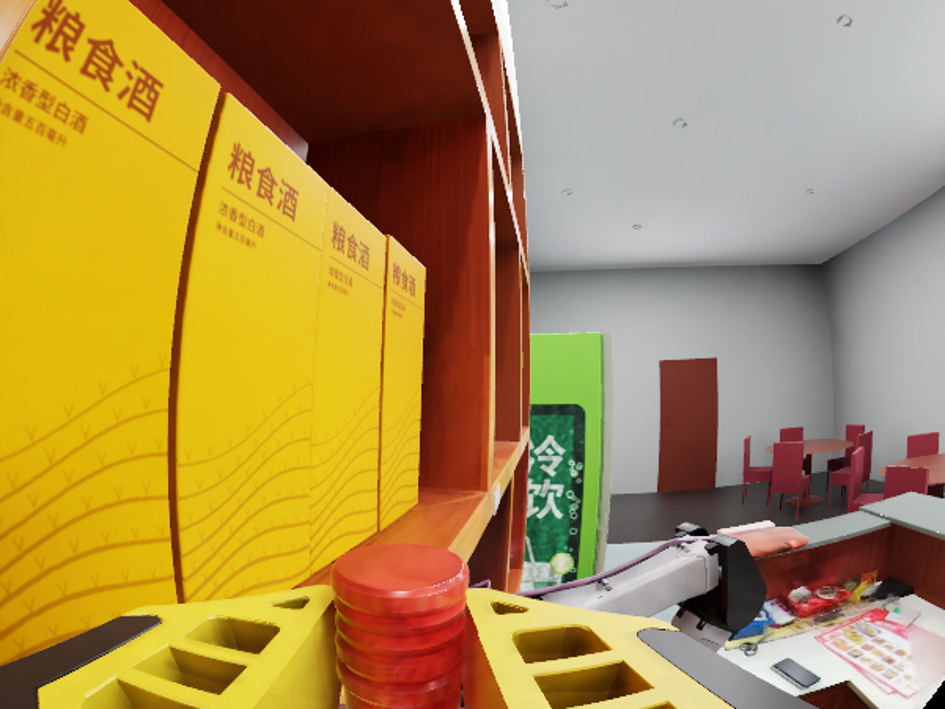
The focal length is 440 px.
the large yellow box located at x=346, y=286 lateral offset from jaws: Left by 4.4 centimeters.
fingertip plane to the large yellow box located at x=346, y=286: 20.7 centimeters.
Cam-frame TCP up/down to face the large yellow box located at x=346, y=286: Up.
